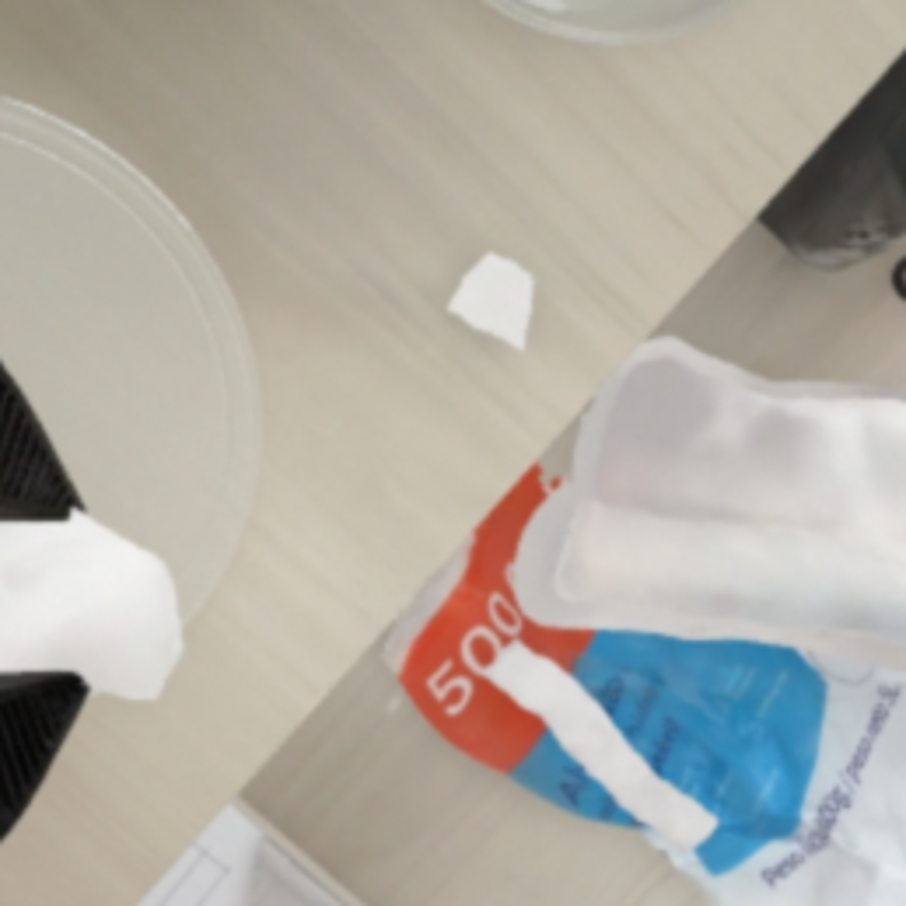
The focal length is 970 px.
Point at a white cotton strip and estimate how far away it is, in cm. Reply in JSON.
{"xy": [610, 760], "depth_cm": 50.4}
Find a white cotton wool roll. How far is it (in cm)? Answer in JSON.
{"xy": [893, 526], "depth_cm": 53.3}
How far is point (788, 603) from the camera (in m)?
0.500
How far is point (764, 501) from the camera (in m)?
0.514
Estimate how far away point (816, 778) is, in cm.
54.7
